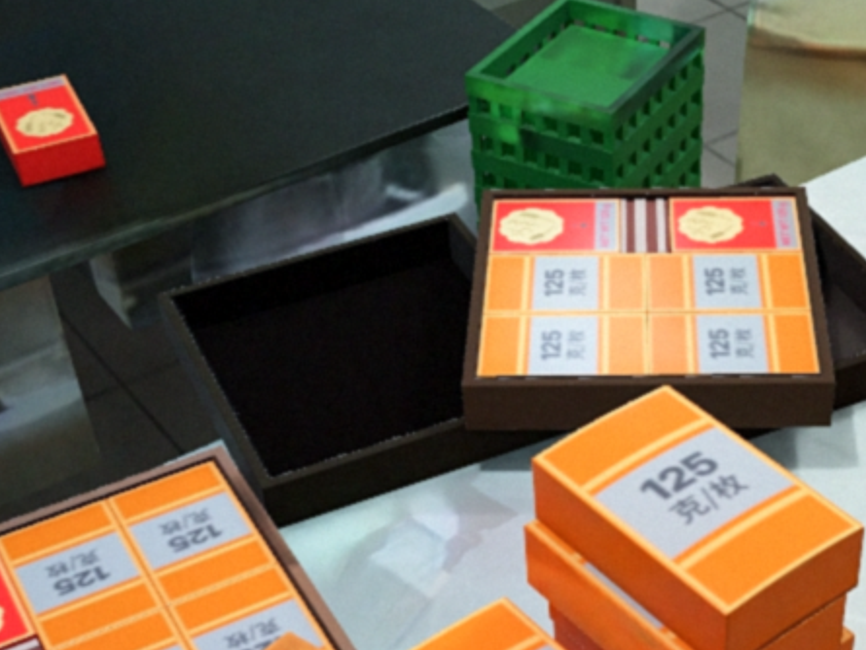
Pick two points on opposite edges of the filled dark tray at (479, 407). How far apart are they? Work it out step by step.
Actual span ≈ 33.1 cm
Edges: (469, 309), (822, 306)
Span in the image = √((822 − 469)² + (309 − 306)²) = 353 px
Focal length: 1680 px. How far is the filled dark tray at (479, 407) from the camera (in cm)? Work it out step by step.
Depth = focal length × actual span ÷ span in the image = 1680 × 33.1 ÷ 353 = 157.5 cm
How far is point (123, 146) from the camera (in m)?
2.028
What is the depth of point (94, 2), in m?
2.284
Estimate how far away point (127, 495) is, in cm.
147.7
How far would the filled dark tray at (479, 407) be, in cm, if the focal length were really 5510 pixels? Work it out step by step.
Depth = focal length × actual span ÷ span in the image = 5510 × 33.1 ÷ 353 = 516.7 cm
